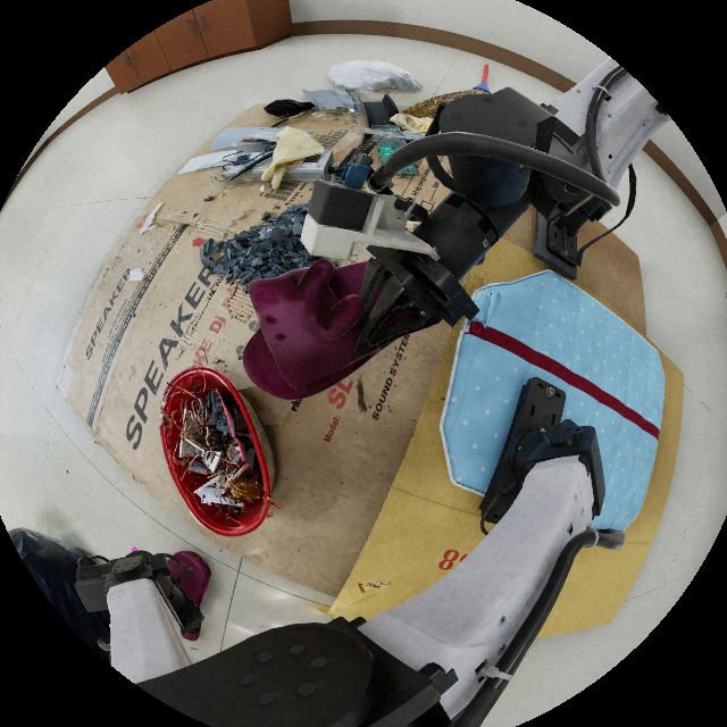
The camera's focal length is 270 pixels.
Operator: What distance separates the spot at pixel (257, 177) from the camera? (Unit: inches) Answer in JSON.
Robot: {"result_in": 16.4}
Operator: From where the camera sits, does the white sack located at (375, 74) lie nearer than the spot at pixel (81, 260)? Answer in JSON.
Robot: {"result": false}
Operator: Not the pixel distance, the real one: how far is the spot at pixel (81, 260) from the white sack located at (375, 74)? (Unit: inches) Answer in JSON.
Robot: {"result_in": 39.9}
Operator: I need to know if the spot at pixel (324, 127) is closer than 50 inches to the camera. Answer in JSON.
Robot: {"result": true}
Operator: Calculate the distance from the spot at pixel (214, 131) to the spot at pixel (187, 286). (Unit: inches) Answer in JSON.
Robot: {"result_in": 22.7}
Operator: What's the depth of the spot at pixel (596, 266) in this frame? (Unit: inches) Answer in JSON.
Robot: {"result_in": 16.2}
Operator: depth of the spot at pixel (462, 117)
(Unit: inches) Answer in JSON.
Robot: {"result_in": 4.0}
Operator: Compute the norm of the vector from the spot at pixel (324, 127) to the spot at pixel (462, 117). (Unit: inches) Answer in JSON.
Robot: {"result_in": 23.2}
